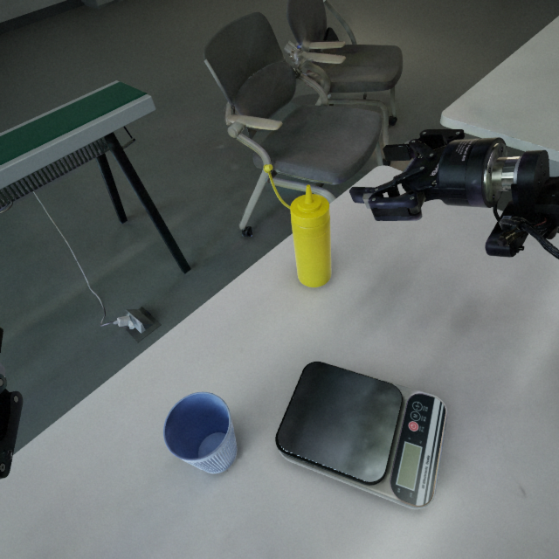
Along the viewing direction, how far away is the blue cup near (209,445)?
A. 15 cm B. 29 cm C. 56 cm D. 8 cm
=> C
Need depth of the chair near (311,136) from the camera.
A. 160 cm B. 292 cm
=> A
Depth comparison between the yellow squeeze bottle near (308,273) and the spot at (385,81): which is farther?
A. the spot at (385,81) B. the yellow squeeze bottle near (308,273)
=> A
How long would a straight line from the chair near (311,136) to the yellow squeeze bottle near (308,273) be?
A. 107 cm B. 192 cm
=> A
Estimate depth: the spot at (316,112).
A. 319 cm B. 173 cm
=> B
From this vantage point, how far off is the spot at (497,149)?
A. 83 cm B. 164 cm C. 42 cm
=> C
